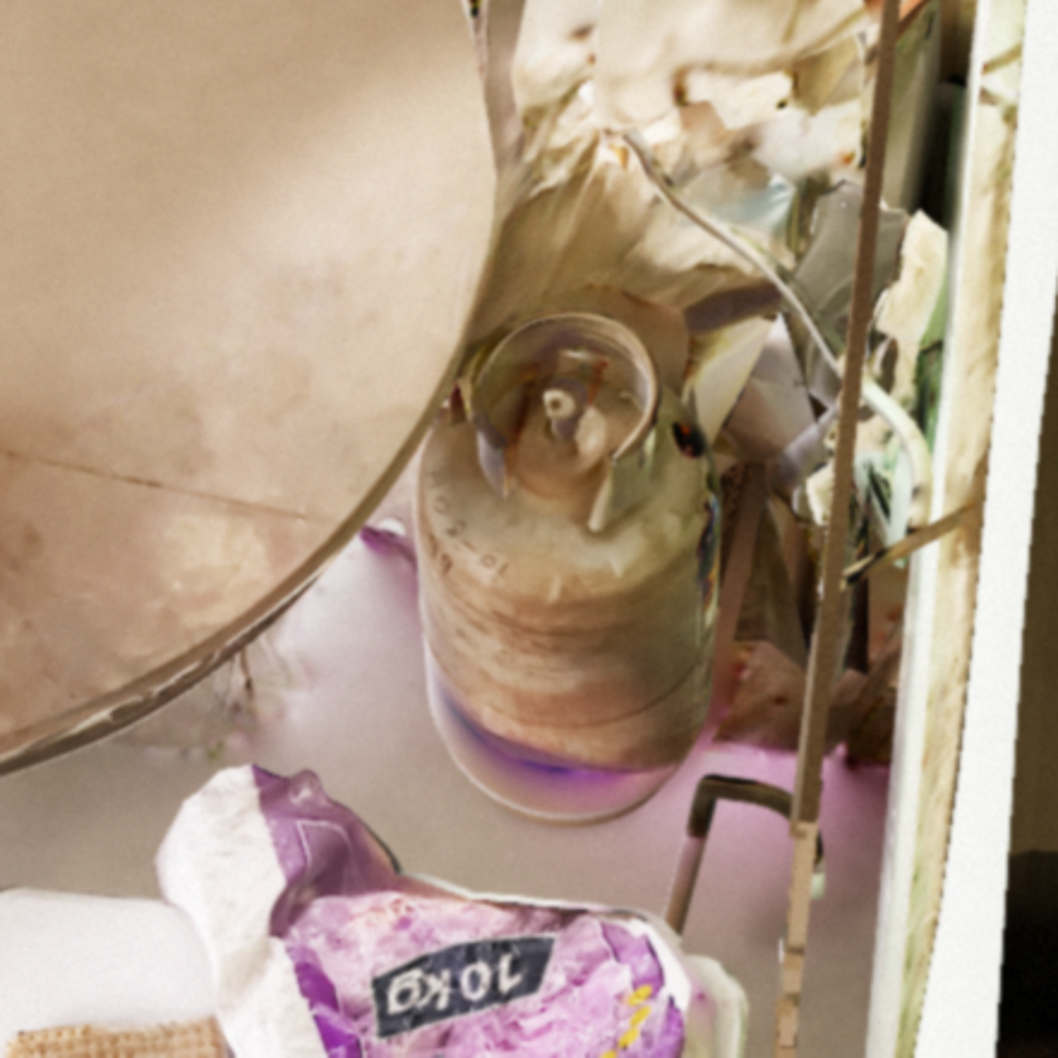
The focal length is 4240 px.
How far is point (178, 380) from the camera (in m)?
4.086
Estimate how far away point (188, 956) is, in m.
3.897
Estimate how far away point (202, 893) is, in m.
3.880
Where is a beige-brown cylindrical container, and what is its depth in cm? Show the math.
Location: (548, 615)
Opposite edges: (418, 567), (719, 567)
Apparent size = 719 - 418 = 301 px
Actual size ≈ 30.7 cm
Depth = focal length · actual size / apparent size = 4240 · 30.7 / 301 = 432.5 cm
